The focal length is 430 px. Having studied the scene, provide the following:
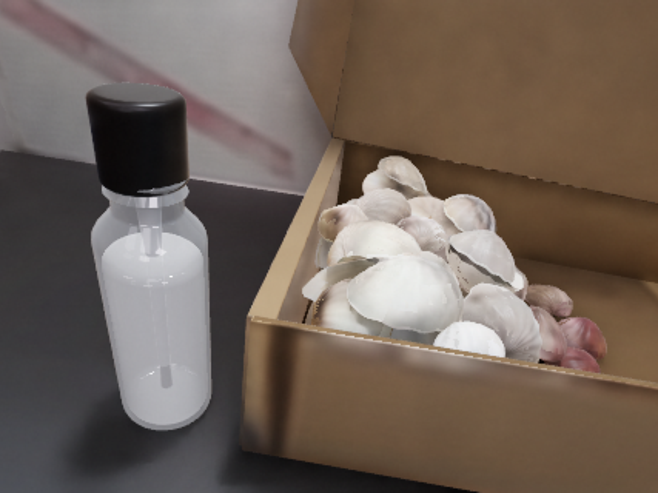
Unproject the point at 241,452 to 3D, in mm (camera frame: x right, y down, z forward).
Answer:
(-22, 51, 107)

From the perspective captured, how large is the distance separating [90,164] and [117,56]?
0.200 feet

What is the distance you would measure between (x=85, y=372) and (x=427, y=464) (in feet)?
0.31

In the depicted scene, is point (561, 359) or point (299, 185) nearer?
point (561, 359)

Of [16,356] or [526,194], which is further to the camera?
[526,194]

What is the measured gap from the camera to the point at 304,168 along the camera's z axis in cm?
22.7

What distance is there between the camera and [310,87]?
6.75 inches

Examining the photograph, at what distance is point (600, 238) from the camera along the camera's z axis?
192 mm

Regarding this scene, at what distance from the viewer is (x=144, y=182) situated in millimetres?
76

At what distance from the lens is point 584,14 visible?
157 mm

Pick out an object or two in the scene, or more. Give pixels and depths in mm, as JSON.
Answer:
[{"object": "bottle", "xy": [157, 372], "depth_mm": 97}, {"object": "black cylinder", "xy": [145, 122], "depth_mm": 71}]

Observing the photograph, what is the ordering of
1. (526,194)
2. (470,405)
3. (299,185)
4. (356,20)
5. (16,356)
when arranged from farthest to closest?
1. (299,185)
2. (526,194)
3. (356,20)
4. (16,356)
5. (470,405)

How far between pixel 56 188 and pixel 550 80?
0.22 metres

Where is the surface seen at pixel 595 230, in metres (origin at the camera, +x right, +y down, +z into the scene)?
(0.122, -0.007, 0.191)

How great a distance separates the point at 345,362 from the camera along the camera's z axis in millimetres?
87

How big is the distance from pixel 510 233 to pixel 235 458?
0.15m

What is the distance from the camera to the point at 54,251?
166 mm

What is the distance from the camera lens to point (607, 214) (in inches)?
7.34
